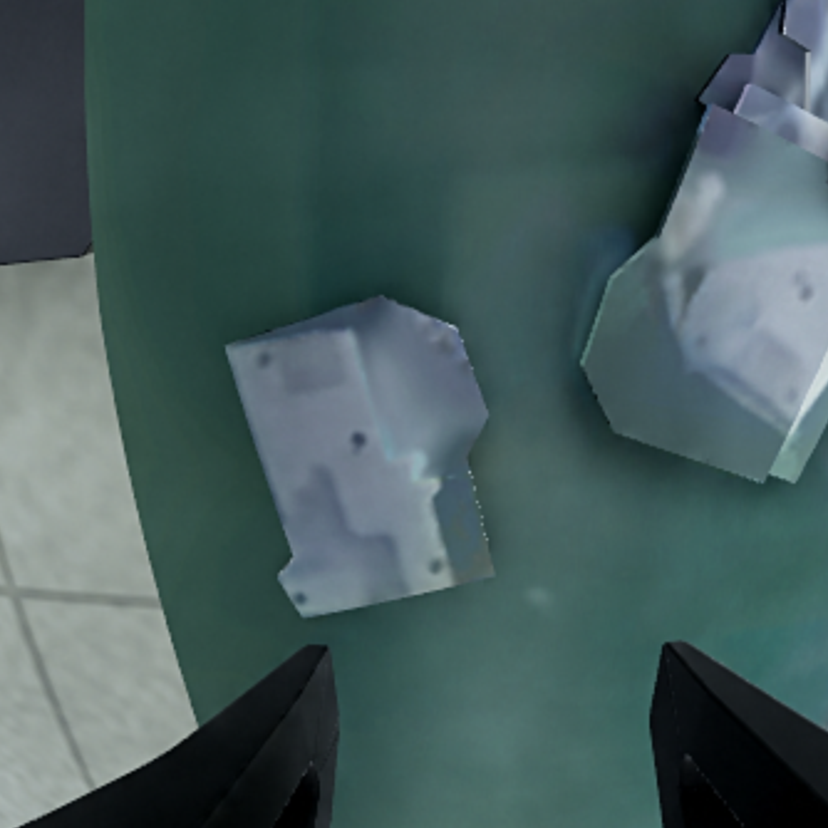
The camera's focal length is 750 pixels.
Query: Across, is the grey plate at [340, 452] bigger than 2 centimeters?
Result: yes
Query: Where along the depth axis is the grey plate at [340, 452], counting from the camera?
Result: It's roughly 11.2 centimeters from the lens.
